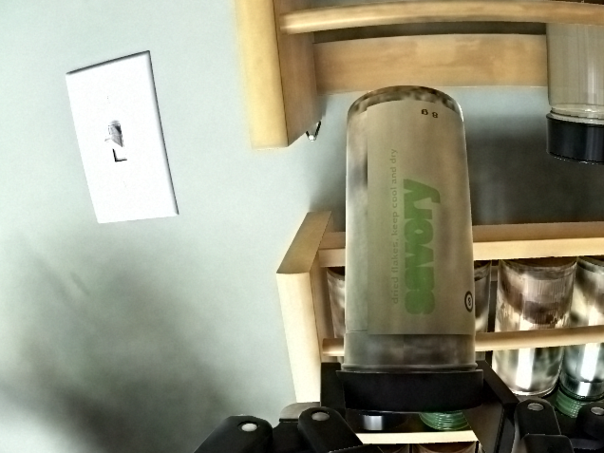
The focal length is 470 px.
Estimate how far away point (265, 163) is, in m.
0.292
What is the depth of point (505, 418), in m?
0.130
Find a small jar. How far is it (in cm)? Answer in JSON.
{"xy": [424, 180], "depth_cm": 14.5}
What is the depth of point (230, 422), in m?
0.114
